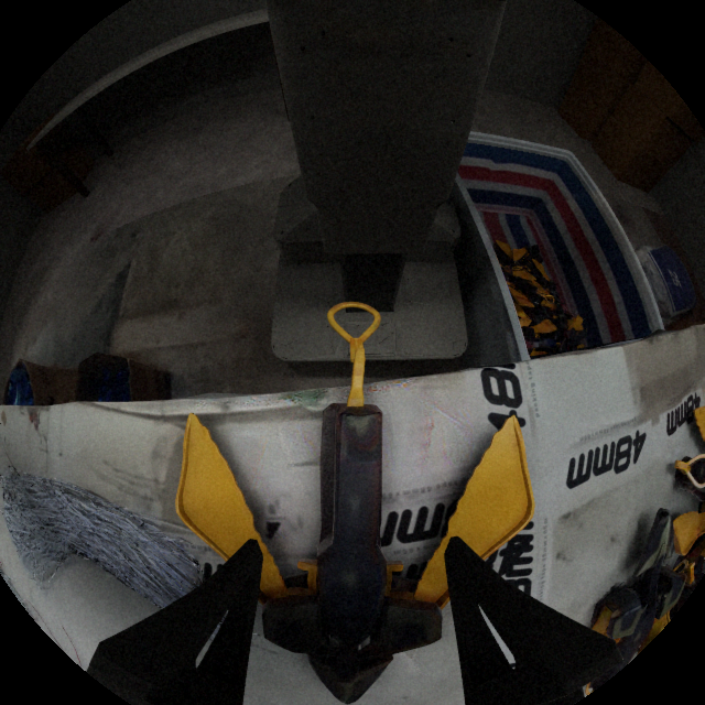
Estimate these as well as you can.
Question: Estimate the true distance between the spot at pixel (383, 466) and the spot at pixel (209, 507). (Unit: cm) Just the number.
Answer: 10.4

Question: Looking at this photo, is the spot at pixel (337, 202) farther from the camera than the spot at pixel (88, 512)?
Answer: Yep

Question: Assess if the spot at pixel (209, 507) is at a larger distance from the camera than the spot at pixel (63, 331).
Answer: Nope

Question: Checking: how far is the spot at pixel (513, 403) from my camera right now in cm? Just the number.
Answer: 16.0

